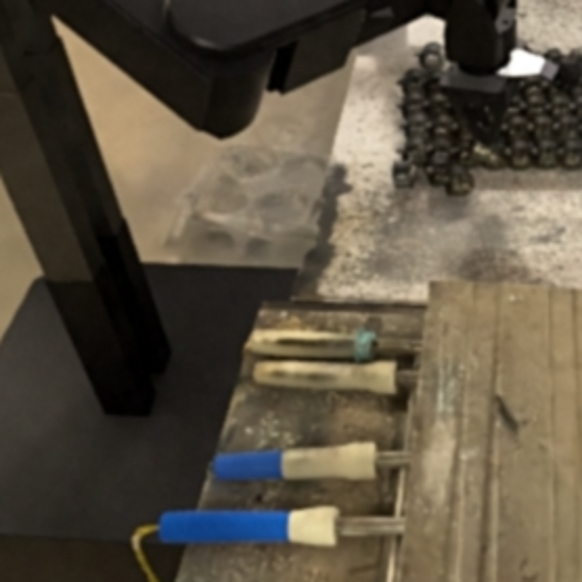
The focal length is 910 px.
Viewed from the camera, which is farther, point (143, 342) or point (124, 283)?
point (143, 342)

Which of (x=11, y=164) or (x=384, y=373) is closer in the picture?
(x=384, y=373)

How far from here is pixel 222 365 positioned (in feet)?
5.74

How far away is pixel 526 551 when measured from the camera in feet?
2.04

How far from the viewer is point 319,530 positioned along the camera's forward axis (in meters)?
0.72

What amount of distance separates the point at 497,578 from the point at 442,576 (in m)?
0.04

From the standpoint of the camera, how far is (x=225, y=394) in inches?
67.12

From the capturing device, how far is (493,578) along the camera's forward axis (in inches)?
24.26

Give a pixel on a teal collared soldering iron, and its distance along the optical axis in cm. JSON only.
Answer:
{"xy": [308, 342], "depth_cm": 84.7}

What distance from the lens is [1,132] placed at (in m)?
1.25

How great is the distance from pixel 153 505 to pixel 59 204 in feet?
1.77

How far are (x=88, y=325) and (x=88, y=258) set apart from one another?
147 mm

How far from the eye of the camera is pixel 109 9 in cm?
70.4

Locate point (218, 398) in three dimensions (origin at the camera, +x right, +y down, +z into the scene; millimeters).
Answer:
(-124, 189, 1701)

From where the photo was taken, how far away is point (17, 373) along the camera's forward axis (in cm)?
180.9

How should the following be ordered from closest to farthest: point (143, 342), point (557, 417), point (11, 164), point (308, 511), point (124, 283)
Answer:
point (557, 417) < point (308, 511) < point (11, 164) < point (124, 283) < point (143, 342)

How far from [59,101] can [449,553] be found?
0.92 metres

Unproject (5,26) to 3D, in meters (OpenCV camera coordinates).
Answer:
(-0.348, -0.328, 1.149)
